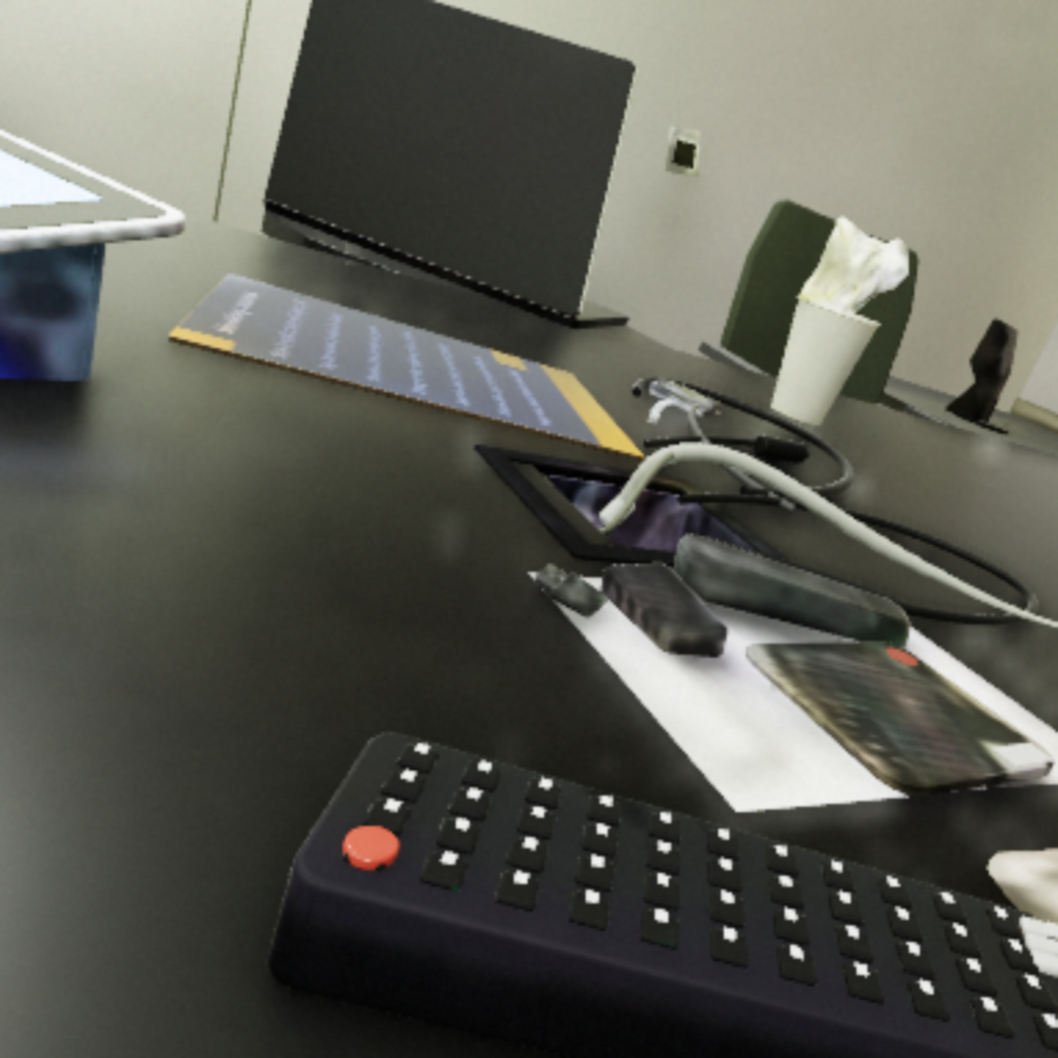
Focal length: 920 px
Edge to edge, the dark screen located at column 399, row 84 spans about 38 cm.
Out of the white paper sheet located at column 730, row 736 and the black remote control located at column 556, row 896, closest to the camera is the black remote control.
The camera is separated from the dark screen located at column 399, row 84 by 100 cm.
